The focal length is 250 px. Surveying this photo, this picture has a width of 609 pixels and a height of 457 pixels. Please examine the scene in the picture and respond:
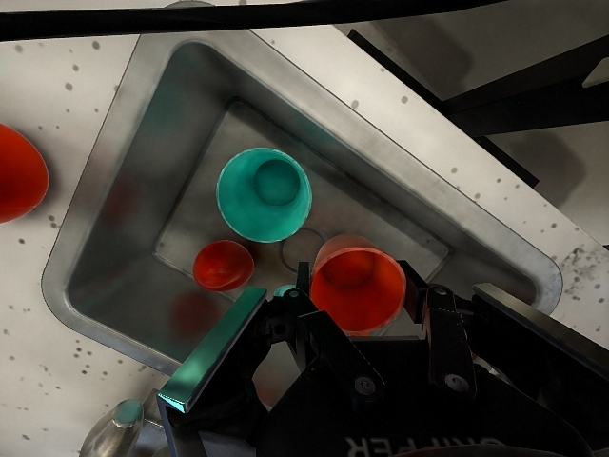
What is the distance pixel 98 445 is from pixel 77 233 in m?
0.097

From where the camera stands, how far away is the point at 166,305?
17.9cm

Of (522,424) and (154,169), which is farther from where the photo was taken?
(154,169)

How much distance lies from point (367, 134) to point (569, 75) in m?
0.335

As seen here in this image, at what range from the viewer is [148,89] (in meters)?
0.111

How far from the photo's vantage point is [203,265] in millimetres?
173

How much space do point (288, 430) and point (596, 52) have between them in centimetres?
43.9

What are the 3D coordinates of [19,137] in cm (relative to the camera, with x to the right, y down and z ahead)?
(-12.4, -4.0, 10.9)

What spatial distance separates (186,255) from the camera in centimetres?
20.6

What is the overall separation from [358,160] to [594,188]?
0.949 meters

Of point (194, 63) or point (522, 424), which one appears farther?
point (194, 63)

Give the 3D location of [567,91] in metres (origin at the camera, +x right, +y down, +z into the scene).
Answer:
(0.305, -0.158, 0.291)

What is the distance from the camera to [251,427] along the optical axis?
67 mm

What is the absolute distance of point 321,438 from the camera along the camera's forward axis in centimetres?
6.1

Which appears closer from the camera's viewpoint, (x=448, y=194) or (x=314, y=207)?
(x=448, y=194)

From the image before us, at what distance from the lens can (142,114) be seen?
114 millimetres

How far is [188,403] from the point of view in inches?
2.58
